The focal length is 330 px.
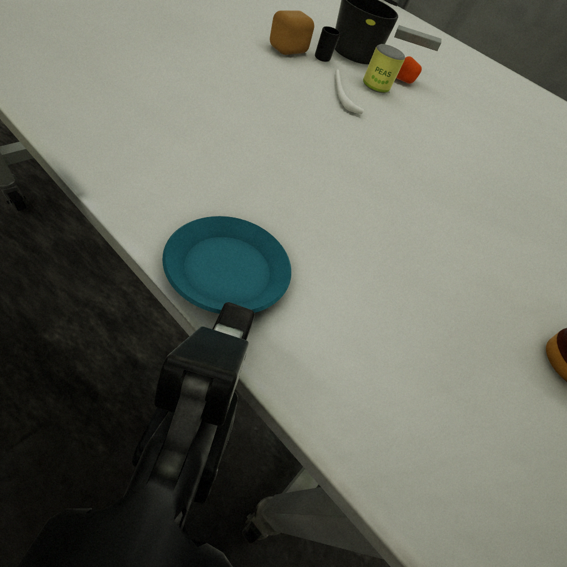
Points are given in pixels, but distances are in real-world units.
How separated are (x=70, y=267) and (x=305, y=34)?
3.342 feet

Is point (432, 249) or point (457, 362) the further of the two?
point (432, 249)

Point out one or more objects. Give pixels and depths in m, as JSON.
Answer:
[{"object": "green can", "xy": [381, 76], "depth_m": 0.496}, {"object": "toy loaf", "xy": [294, 27], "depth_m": 0.481}, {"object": "blue dish", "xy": [197, 272], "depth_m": 0.245}, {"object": "white curved rod", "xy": [354, 107], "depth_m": 0.450}, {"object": "black beaker", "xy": [326, 53], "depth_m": 0.525}]

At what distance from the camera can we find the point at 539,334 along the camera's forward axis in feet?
0.988

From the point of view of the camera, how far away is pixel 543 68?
1.198 metres

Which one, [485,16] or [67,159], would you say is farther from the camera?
[485,16]

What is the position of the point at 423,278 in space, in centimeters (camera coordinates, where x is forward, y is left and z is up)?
(30.7, -13.0, 0.4)

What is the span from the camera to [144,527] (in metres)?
0.103

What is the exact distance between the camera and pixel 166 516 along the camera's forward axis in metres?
0.107

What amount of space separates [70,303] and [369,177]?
1030 millimetres

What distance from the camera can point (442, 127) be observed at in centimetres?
50.1

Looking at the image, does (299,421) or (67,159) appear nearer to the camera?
(299,421)

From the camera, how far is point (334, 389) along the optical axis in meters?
0.227

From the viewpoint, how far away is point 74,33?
40.9 centimetres

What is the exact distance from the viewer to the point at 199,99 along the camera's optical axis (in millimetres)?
390

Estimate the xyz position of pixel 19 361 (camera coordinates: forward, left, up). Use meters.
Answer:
(0.915, 0.734, -0.216)

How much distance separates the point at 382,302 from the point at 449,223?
15.5 cm

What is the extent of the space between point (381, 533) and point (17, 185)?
1.584m
